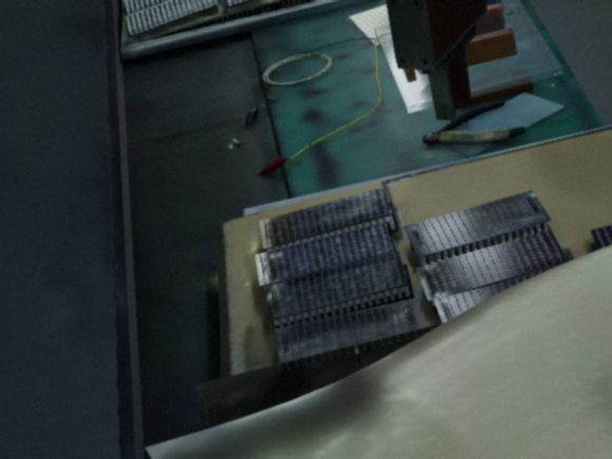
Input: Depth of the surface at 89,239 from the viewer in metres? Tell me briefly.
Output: Roughly 2.12 metres.
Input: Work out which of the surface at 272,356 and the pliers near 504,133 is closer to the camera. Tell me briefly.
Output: The surface at 272,356, it seems.
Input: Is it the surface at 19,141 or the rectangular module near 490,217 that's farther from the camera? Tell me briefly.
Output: The surface at 19,141.
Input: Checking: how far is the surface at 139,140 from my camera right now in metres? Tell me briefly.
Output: I'd say 2.41 metres.
